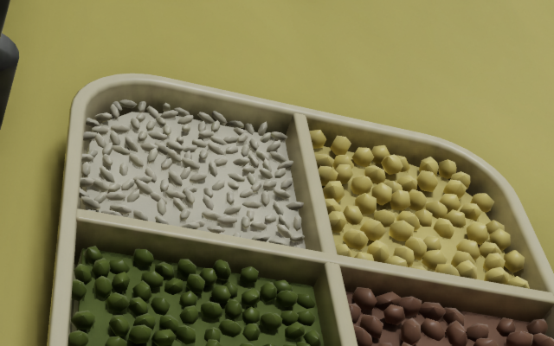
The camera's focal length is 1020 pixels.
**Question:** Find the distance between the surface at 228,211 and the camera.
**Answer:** About 12.3 inches

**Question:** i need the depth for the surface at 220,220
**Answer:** About 12.1 inches

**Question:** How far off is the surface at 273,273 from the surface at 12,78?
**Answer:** About 3.7 inches

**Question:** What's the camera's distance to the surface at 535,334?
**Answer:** About 12.1 inches

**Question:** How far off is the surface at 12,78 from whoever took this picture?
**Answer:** About 11.3 inches

